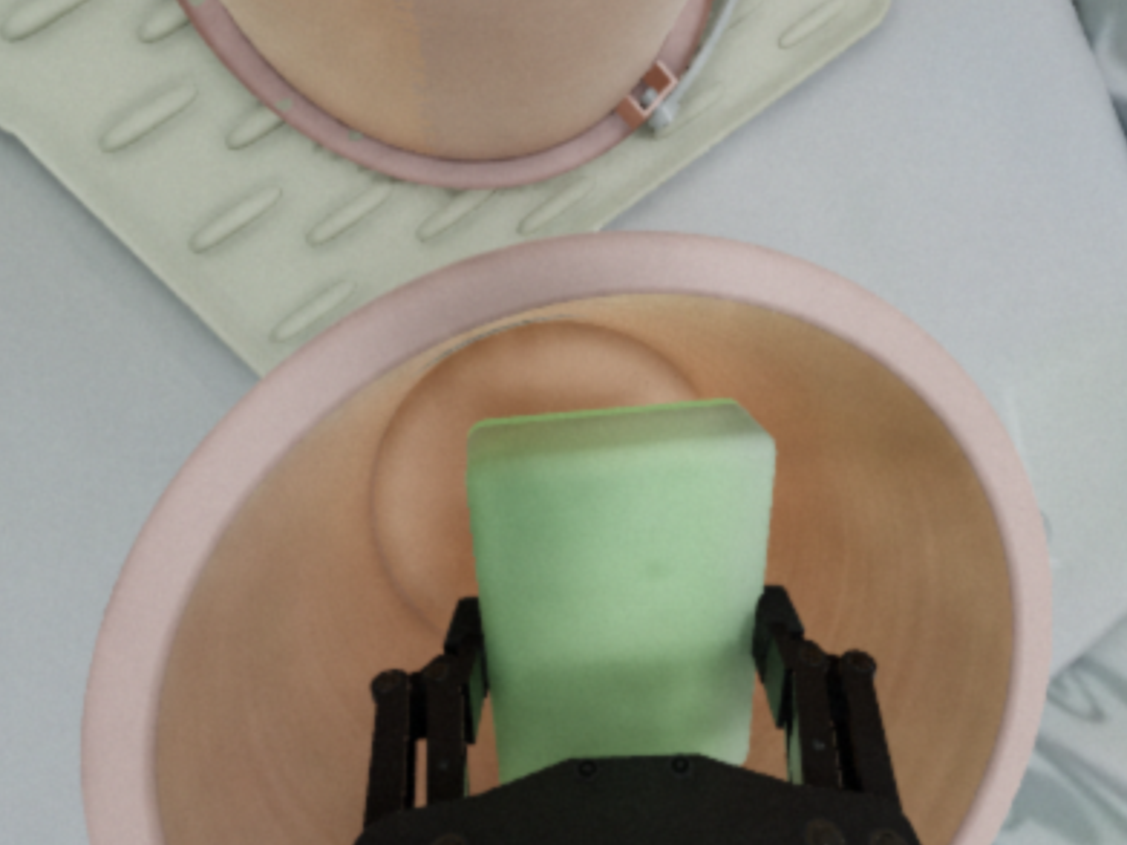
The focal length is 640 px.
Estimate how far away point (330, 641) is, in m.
0.19
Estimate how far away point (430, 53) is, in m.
0.15
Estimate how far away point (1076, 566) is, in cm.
35.5
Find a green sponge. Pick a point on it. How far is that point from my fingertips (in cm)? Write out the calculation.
Where the fingertips would meet: pixel (622, 612), depth ≈ 16.9 cm
Green sponge: pixel (595, 555), depth ≈ 14.4 cm
Forward = object depth - fingertip depth = 14.4 - 16.9 = -2.5 cm
Right of the fingertips ≈ -0.6 cm
Down from the fingertips ≈ -2.1 cm
Distance = sqrt(forward^2 + right^2 + down^2) = sqrt((-2.5)^2 + (-0.6)^2 + (-2.1)^2) = 3.3 cm
